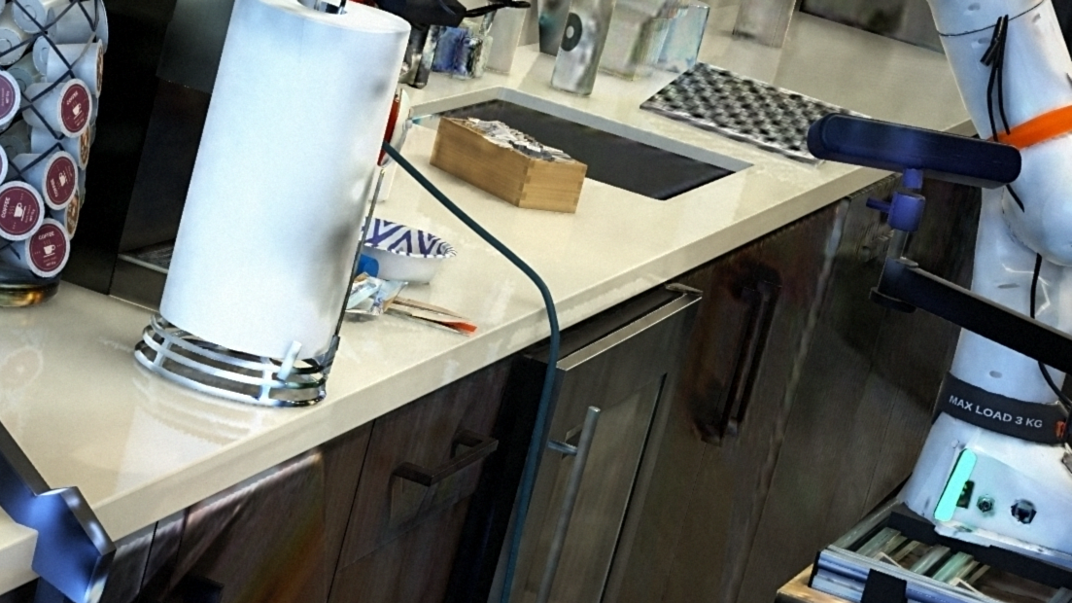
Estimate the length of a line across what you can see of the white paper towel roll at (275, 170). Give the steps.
Physical span ≈ 14.7 cm
Opposite edges: (198, 152), (369, 194)
Span in pixels = √((369 - 198)² + (194 - 152)²) = 176 px
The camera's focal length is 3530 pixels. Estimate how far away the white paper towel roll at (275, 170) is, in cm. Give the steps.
Depth = focal length × physical span / span in pixels = 3530 × 14.7 / 176 = 294.8 cm
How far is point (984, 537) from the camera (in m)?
3.41
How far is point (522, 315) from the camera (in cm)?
355.0
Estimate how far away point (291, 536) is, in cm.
305.4
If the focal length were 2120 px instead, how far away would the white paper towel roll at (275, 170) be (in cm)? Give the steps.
Depth = focal length × physical span / span in pixels = 2120 × 14.7 / 176 = 177.1 cm
